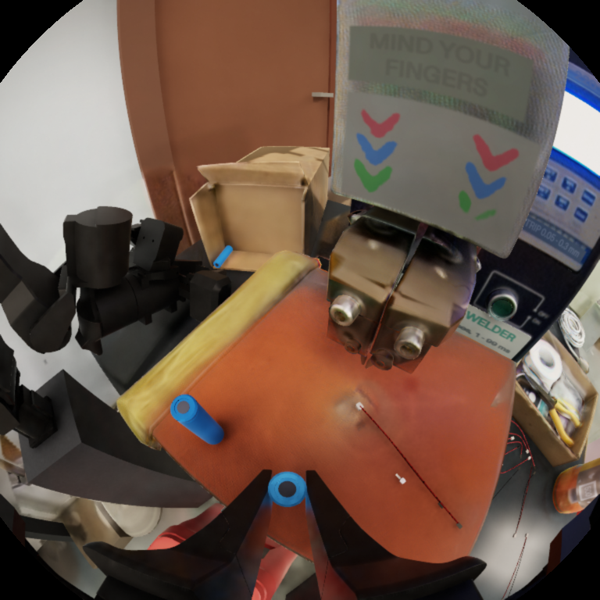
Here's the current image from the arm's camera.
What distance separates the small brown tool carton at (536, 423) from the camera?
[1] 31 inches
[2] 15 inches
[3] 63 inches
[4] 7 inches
4
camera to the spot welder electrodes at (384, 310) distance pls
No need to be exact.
3 inches
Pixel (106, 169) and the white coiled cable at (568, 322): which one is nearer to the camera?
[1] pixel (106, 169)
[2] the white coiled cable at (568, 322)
2
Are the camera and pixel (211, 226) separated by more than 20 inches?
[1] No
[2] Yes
1
